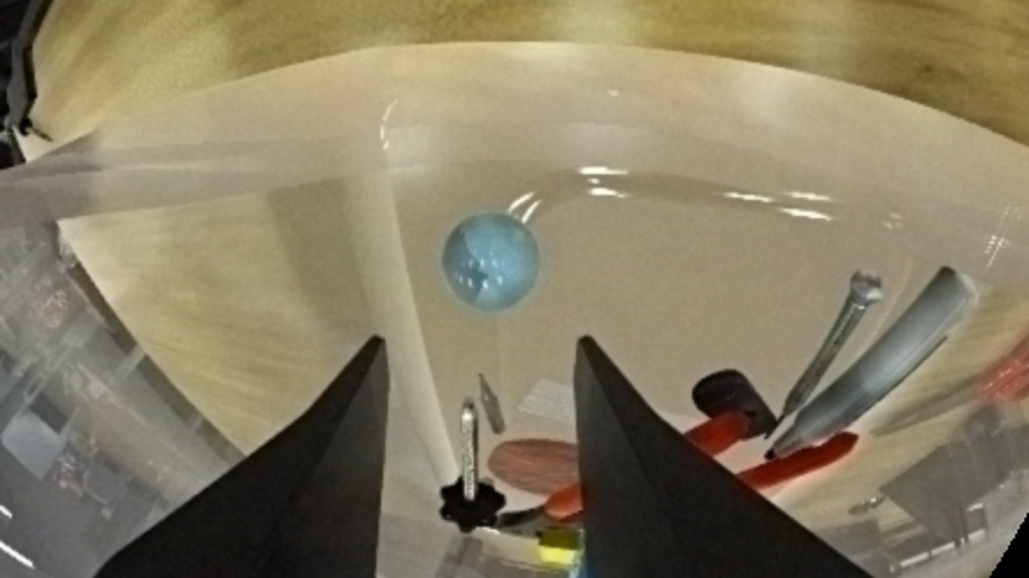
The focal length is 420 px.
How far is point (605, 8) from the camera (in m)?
0.075
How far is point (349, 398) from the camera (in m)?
0.063
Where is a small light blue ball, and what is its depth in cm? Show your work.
Pixel: (493, 282)
Edges: (491, 211), (491, 312)
Span in the image = 312 − 211 = 101 px
True span ≈ 2.3 cm
Distance from the camera = focal length × true span ÷ span in the image = 420 × 2.3 ÷ 101 = 9.6 cm
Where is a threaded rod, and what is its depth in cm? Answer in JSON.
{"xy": [468, 504], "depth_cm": 18.9}
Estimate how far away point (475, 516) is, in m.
0.186
